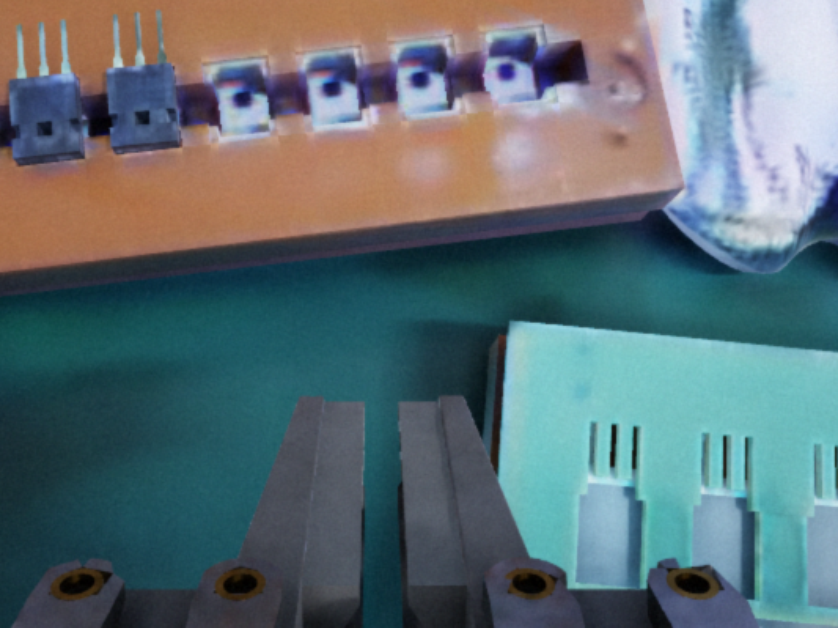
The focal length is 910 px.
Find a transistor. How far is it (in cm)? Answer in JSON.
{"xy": [153, 88], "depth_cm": 22.2}
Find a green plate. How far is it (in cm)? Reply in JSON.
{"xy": [612, 482], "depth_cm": 22.9}
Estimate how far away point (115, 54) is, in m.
0.226
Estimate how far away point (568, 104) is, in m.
0.228
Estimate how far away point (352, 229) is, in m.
0.219
